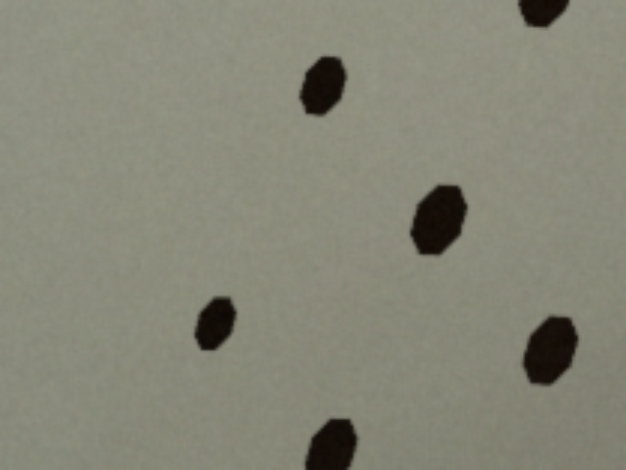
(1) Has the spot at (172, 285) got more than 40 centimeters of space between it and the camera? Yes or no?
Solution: yes
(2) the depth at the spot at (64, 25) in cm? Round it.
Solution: 59 centimeters
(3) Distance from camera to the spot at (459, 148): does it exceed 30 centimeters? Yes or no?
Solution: yes
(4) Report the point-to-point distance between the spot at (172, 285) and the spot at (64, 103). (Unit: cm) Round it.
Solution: 2 centimeters
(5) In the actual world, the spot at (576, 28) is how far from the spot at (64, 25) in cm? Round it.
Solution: 6 centimeters
